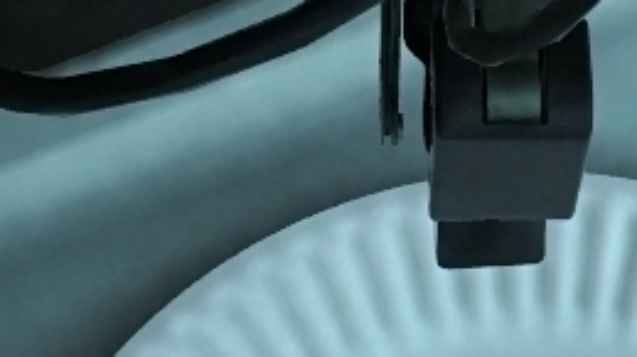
Depth of the surface at 628,65 from the viewer?
A) 49 cm
B) 18 cm
C) 30 cm
D) 80 cm
Answer:
D
Who's closer to the camera, the surface at 446,114 or the surface at 75,35?
A) the surface at 75,35
B) the surface at 446,114
Answer:
B
distance from camera to the surface at 416,328?
A) 168 cm
B) 781 cm
C) 363 cm
D) 78 cm
Answer:
D
